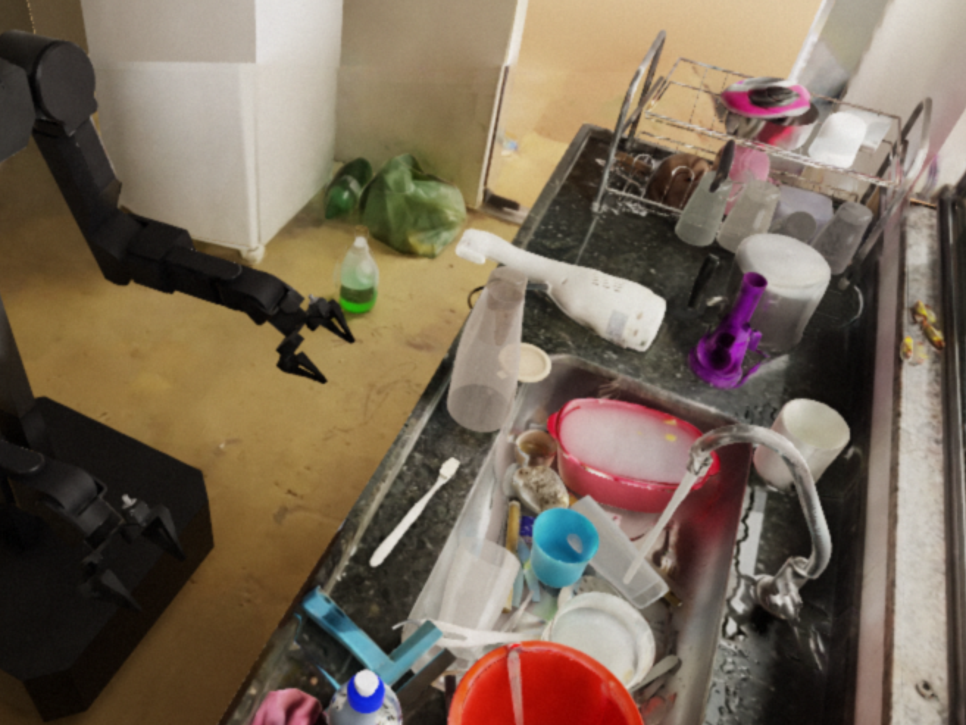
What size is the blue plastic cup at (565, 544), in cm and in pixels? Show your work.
Physical size: about 10.2 cm
Endpoints: (563, 586), (567, 509)
Size in pixels = sqrt((567 - 563)^2 + (586 - 509)^2) = 77 px
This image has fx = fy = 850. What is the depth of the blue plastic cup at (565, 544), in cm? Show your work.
Distance = focal length * physical size / size in pixels = 850 * 10.2 / 77 = 112.6 cm
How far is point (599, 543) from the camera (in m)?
1.10
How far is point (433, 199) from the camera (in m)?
3.16
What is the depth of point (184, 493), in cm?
203.8
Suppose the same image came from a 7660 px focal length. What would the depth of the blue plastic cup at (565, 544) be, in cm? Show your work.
Distance = focal length * physical size / size in pixels = 7660 * 10.2 / 77 = 1014.7 cm
